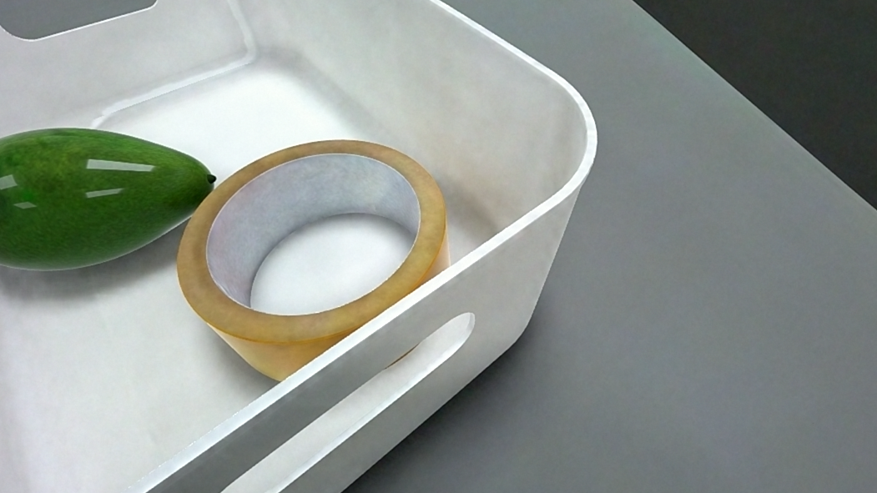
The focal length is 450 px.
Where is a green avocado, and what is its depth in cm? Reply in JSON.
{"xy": [24, 223], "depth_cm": 16.1}
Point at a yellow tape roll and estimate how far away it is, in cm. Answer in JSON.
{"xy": [235, 213], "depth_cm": 17.7}
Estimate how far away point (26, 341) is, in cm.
17.5
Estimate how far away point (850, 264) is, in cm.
21.0
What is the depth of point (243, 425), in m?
0.074
